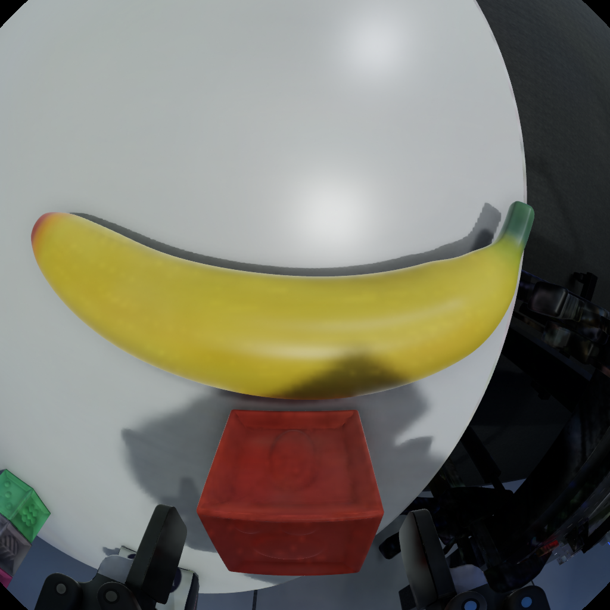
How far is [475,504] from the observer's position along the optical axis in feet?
0.627

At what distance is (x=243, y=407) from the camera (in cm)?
11.2

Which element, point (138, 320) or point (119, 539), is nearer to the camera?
point (138, 320)

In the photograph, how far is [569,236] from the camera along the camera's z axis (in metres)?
0.797

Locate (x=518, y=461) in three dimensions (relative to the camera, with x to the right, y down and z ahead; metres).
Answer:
(1.269, 0.933, 1.167)

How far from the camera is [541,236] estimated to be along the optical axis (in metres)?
0.802

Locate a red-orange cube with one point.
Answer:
(311, 461)

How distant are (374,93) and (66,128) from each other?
0.129 meters

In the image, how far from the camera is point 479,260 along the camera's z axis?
70 mm

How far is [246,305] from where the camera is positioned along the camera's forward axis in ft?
0.216

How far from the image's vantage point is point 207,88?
0.076 meters

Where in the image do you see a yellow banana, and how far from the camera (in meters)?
(385, 351), 0.066 meters

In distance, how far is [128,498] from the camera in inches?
5.50

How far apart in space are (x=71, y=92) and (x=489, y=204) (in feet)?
0.609

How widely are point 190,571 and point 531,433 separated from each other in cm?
170.1

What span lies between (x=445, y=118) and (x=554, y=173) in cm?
122.4

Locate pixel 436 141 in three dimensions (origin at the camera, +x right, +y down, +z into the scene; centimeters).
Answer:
(4.7, -5.8, 8.2)

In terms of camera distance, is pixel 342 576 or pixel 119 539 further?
pixel 342 576

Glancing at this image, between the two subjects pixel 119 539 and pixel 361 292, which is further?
pixel 119 539
